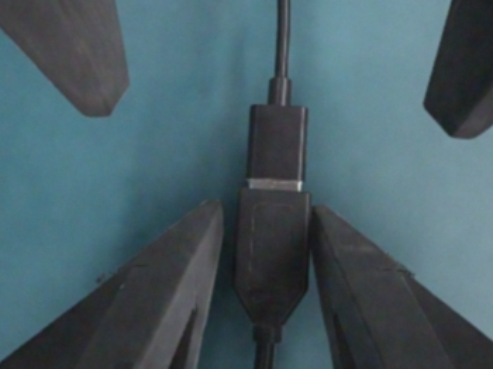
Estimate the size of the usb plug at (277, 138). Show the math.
Actual span ≈ 2.7 cm
Edge pixels: (274, 189), (281, 77)
Span in pixels = √((281 - 274)² + (189 - 77)²) = 112 px
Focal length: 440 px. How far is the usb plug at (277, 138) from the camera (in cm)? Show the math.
Depth = focal length · actual span / span in pixels = 440 · 2.7 / 112 = 10.6 cm
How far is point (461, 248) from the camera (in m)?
0.12
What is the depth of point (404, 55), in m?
0.13
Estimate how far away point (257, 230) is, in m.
0.10
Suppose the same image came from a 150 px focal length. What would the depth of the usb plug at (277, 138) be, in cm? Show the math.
Depth = focal length · actual span / span in pixels = 150 · 2.7 / 112 = 3.6 cm
